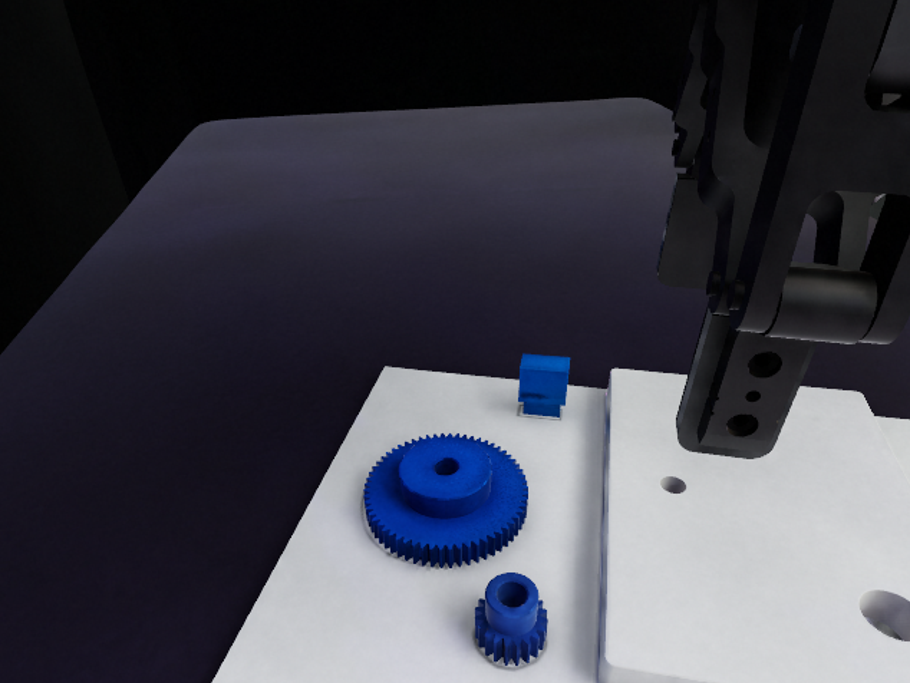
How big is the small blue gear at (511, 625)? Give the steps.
Real size ≈ 2.5 cm
Edge pixels: (511, 572), (511, 658)
Size in pixels = 658 - 572 = 86 px
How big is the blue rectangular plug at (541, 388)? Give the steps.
Real size ≈ 2.8 cm
Edge pixels: (539, 415), (545, 356)
Size in pixels = √((545 - 539)² + (415 - 356)²) = 59 px
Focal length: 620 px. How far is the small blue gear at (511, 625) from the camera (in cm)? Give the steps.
Depth = focal length · real size / size in pixels = 620 · 2.5 / 86 = 18.0 cm
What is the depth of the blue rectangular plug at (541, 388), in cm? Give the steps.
Depth = focal length · real size / size in pixels = 620 · 2.8 / 59 = 29.4 cm
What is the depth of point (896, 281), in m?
0.096
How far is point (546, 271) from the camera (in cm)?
41.9
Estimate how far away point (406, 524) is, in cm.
21.8
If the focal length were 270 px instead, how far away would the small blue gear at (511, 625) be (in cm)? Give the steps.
Depth = focal length · real size / size in pixels = 270 · 2.5 / 86 = 7.8 cm
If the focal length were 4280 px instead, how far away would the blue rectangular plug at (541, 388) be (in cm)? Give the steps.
Depth = focal length · real size / size in pixels = 4280 · 2.8 / 59 = 203.1 cm
